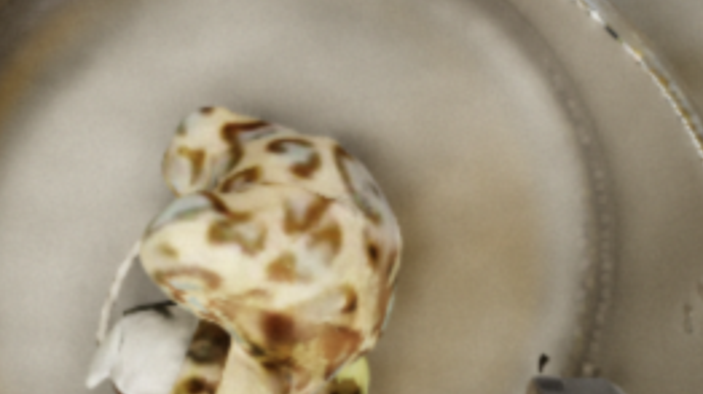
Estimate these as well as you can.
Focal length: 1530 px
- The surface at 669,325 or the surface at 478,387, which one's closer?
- The surface at 669,325.
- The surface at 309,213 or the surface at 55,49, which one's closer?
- The surface at 309,213.
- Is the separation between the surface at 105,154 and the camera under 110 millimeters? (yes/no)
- No.
